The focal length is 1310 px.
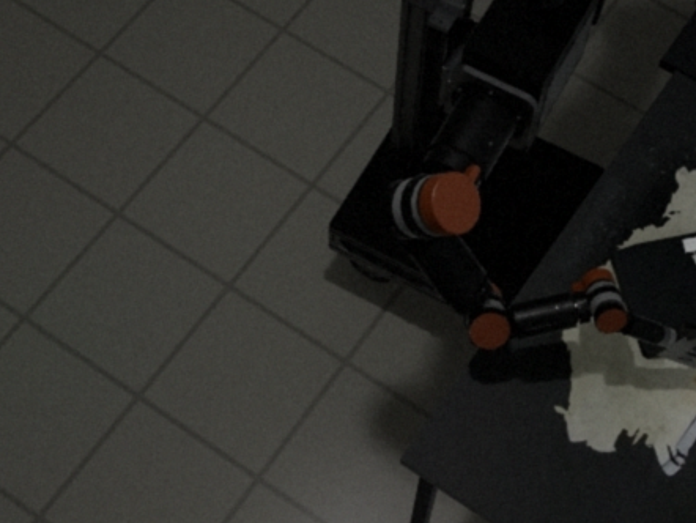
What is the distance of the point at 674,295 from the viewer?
9.489ft

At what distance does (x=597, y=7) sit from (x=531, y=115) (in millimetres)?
374

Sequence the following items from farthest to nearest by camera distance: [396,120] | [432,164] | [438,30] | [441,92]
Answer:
[396,120], [441,92], [438,30], [432,164]

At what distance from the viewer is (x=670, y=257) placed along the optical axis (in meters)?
2.933

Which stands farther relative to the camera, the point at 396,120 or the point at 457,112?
the point at 396,120

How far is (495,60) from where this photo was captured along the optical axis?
261.5cm

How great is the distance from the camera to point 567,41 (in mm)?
2637

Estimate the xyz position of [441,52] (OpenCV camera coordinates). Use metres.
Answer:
(0.204, -0.455, 2.845)

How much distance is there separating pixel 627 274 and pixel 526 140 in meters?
0.426

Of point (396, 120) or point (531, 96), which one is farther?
point (396, 120)

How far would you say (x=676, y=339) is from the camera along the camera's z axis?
268.7cm

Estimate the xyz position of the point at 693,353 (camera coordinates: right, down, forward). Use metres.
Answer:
(0.730, 0.195, 2.744)

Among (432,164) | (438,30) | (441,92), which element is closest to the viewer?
(432,164)

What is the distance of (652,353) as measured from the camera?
283.1 centimetres

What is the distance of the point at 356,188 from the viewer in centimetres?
345.4

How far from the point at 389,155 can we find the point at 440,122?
30.5 centimetres

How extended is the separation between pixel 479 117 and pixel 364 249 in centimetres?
87.4

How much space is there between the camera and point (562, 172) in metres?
3.482

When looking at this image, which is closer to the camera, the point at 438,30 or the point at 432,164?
the point at 432,164

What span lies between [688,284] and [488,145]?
0.635 m

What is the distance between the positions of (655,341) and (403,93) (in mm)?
873

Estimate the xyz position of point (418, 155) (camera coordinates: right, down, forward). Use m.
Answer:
(0.174, -0.265, 3.260)

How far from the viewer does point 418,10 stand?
2807 millimetres
